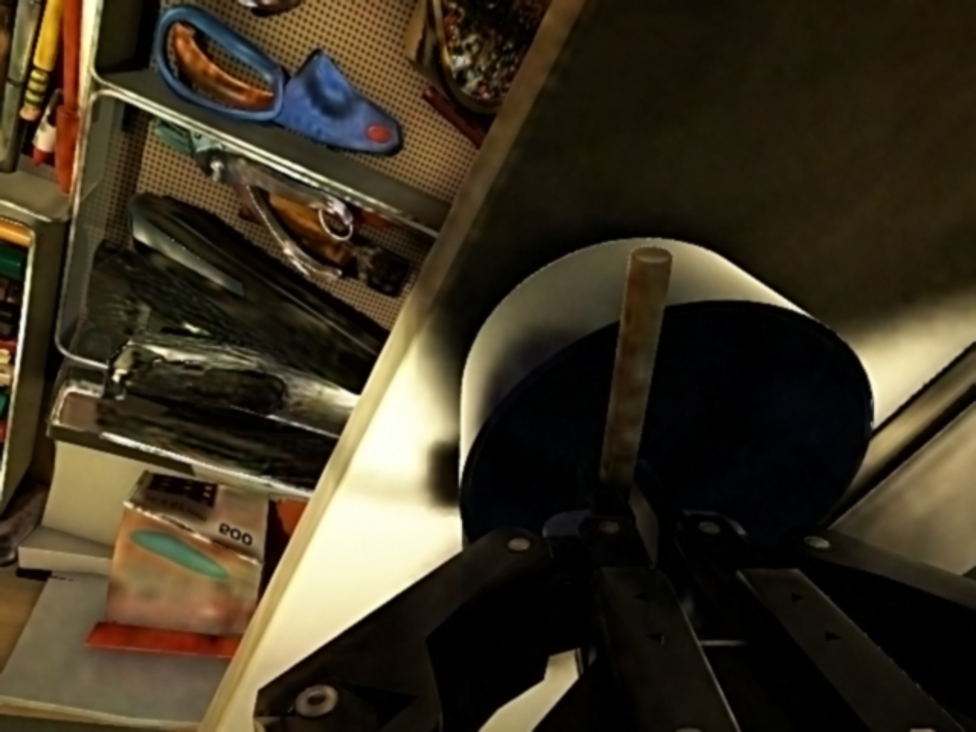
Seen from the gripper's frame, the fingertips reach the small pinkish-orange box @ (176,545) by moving 229 mm to the left, 128 mm down and 209 mm forward.
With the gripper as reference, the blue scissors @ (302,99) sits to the left.
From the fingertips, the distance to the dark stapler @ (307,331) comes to 235 mm.
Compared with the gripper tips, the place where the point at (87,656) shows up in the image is lower.
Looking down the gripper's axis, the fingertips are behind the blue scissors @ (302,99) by 170 mm.
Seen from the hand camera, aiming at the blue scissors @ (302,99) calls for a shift up.
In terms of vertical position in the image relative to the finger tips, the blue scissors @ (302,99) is further up.
